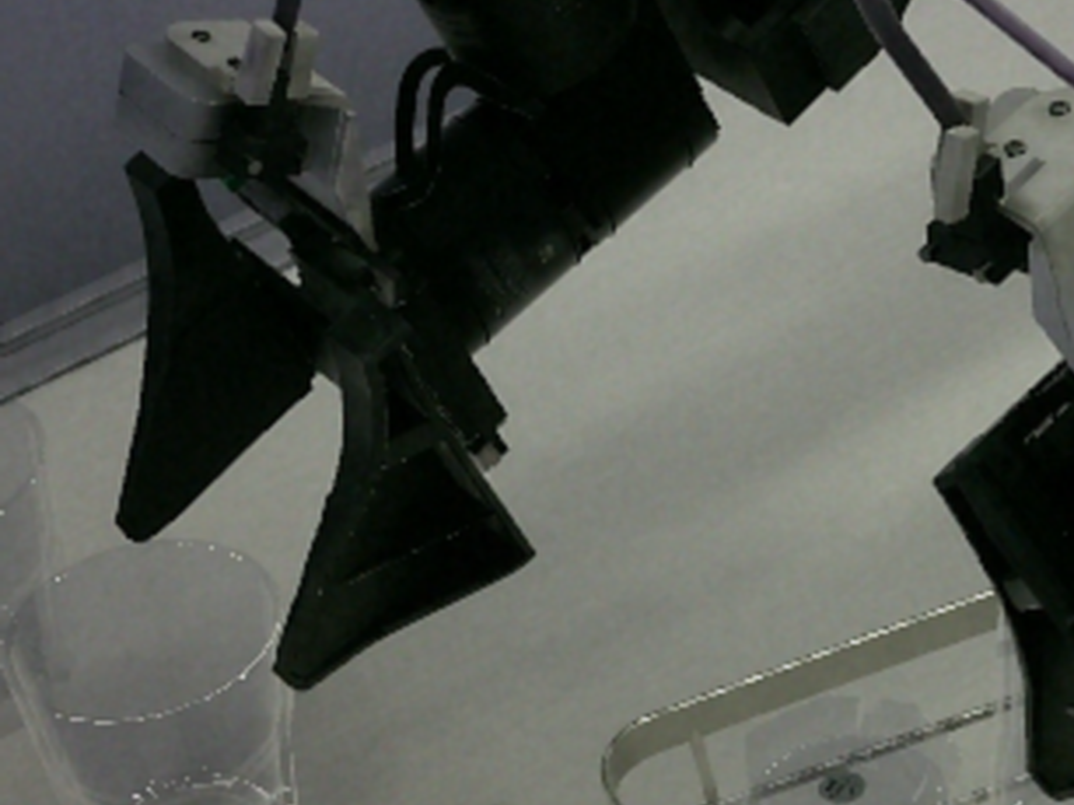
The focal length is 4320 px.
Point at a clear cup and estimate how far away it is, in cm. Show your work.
Pixel: (131, 740)
Opposite edges: (39, 748), (290, 713)
Span in the image = sqrt((290 - 39)**2 + (748 - 713)**2) = 253 px
Actual span ~ 7.3 cm
Distance from the camera = focal length * actual span / span in the image = 4320 * 7.3 / 253 = 124.6 cm
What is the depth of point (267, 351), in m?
1.316
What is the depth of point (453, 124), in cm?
127.2
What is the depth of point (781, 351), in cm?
149.6
